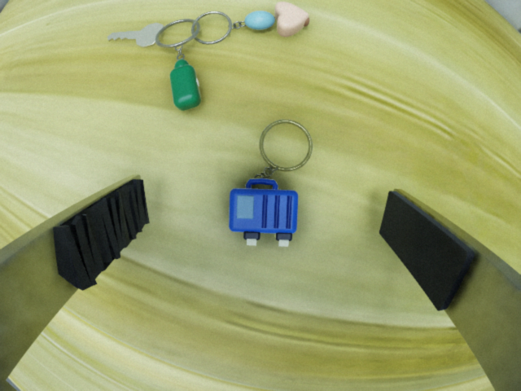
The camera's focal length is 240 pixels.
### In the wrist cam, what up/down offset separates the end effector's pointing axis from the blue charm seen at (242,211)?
down: 5 mm

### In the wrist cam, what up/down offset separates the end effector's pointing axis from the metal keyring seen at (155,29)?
up: 91 mm

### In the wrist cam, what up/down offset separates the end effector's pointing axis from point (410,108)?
up: 43 mm

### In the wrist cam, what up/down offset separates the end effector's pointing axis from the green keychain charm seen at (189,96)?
up: 43 mm

